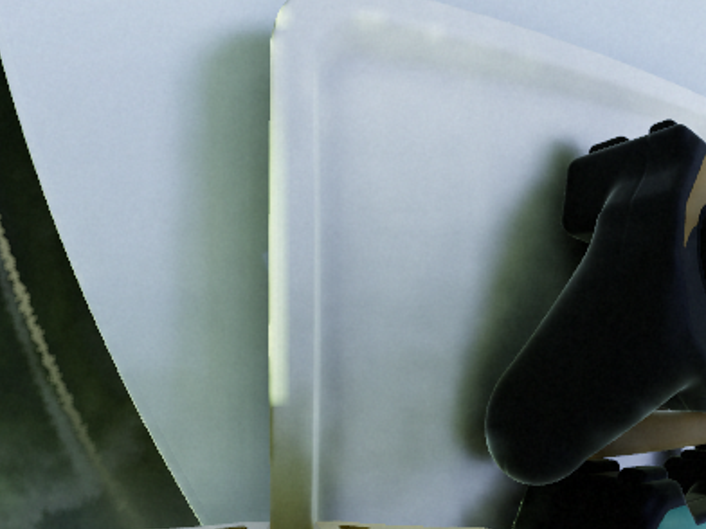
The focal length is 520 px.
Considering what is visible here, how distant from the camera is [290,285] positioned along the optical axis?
0.093m

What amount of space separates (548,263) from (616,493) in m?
0.065

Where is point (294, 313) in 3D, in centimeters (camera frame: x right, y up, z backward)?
(-1.0, -0.9, -9.3)

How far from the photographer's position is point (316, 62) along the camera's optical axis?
0.097 meters

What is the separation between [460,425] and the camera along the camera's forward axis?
0.411ft

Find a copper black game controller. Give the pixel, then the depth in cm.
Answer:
[658,317], 9.6 cm

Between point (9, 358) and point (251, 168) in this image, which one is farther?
point (9, 358)

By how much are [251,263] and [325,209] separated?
0.029m

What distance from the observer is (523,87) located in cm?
13.2

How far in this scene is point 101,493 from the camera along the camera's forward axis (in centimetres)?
54.1

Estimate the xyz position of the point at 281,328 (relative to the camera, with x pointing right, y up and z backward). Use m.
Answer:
(-0.012, -0.011, -0.092)

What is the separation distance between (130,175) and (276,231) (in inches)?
1.82

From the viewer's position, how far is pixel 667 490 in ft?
0.358

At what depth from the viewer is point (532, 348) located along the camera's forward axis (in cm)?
11.5

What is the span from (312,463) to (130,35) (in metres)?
0.106

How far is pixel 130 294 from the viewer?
11.4 centimetres

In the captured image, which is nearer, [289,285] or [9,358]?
[289,285]
